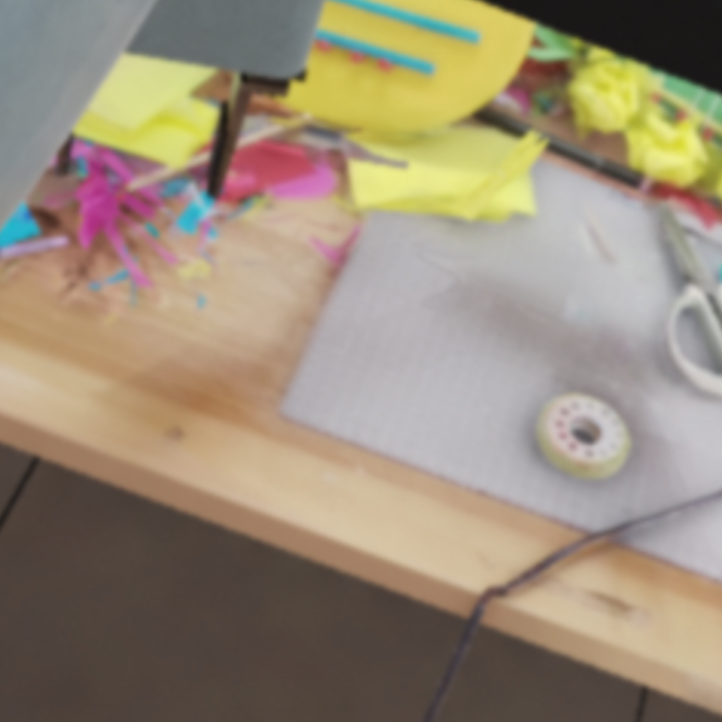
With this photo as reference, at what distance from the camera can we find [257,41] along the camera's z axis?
994mm

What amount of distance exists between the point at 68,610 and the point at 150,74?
79.1cm

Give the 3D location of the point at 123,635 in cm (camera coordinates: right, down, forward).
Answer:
(-22.7, 26.3, 180.2)

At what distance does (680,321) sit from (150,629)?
2.657 ft

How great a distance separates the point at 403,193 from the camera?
3.877 feet

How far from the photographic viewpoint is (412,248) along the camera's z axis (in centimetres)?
115.9

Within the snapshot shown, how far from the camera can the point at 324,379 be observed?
1.07 meters

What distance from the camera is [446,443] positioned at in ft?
3.47

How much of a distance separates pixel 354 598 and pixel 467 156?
2.536 feet

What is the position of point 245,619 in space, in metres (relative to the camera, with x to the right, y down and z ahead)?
(-0.114, 0.256, 1.844)

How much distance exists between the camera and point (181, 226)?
112.4 centimetres

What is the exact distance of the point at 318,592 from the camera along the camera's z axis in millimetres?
1885

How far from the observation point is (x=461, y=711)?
182.9 centimetres
